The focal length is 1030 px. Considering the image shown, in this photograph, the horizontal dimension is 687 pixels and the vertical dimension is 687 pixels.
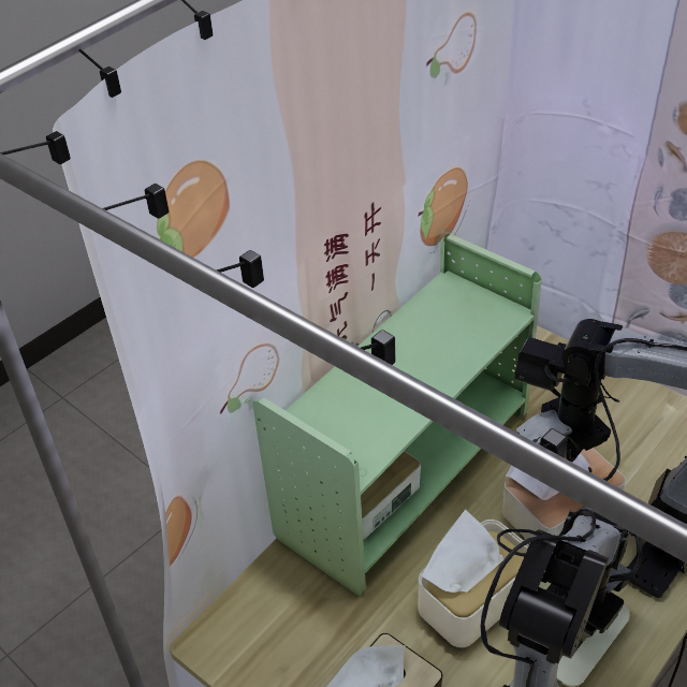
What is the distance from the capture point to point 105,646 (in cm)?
249.2

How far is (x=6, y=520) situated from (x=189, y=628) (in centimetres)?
127.7

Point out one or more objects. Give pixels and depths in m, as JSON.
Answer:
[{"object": "tissue box", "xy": [409, 487], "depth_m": 1.746}]

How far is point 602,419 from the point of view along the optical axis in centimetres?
196.4

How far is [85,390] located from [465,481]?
160.0cm

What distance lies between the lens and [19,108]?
9.044ft

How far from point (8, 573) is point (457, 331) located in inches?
59.77

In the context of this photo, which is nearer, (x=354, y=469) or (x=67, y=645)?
(x=354, y=469)

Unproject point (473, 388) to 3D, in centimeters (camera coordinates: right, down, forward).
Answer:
(24.7, 8.4, 194.8)

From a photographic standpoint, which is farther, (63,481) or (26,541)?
(26,541)

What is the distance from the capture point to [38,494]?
2.837m

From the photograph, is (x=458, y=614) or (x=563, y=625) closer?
(x=563, y=625)

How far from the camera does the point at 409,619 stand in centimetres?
167.6

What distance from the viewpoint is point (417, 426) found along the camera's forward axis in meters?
1.607

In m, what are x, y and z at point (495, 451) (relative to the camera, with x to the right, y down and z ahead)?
(0.097, 0.069, 0.656)

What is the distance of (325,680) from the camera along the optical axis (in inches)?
63.27

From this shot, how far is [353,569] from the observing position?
1.664 meters

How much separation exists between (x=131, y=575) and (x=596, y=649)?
140.4 centimetres
